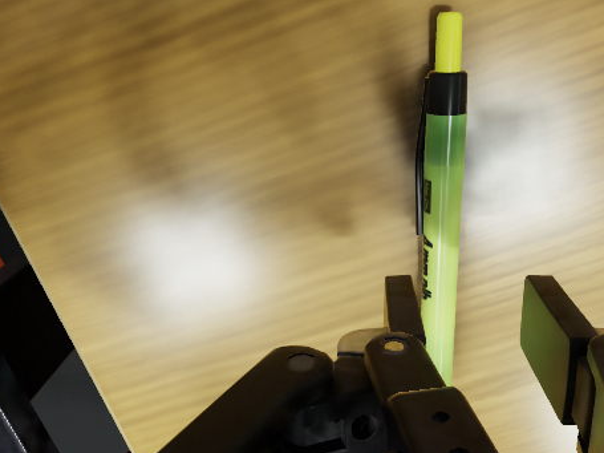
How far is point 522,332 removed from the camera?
0.17 meters

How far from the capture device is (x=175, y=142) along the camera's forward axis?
218 mm

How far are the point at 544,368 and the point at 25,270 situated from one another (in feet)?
1.21

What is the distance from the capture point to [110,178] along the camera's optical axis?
0.22m

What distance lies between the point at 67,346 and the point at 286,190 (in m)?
0.29

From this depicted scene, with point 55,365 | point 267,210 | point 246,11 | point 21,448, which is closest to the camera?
point 246,11

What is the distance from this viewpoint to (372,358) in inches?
4.72

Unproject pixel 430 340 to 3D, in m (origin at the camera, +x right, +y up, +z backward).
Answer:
(0.046, -0.041, -0.223)

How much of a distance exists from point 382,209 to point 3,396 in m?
0.17

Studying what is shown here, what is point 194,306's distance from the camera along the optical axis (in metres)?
0.24

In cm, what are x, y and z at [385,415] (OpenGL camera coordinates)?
(1.4, -3.2, -10.7)

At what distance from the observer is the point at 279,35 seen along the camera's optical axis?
204 mm

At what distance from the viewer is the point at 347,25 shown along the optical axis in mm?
202

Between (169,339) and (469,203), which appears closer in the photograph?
(469,203)

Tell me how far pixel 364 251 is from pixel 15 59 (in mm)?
135

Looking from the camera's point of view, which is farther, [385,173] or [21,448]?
[21,448]

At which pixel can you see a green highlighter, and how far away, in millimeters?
[446,133], 197 millimeters

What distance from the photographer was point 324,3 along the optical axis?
7.87 inches
